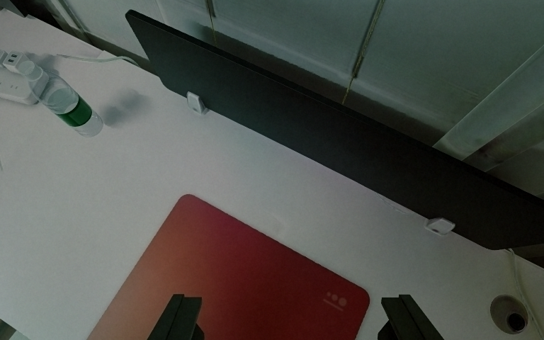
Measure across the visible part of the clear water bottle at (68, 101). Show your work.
Physical span ≈ 5.9 cm
Endpoints: (55, 114), (77, 93)
Span in the image = √((77 − 55)² + (114 − 93)²) = 30 px
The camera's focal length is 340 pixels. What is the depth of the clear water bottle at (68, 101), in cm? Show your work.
Depth = focal length × physical span ÷ span in the image = 340 × 5.9 ÷ 30 = 66.9 cm
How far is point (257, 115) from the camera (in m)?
0.685
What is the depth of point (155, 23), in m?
0.572
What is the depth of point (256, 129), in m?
0.755
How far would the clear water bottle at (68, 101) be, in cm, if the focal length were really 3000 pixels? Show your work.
Depth = focal length × physical span ÷ span in the image = 3000 × 5.9 ÷ 30 = 590.0 cm
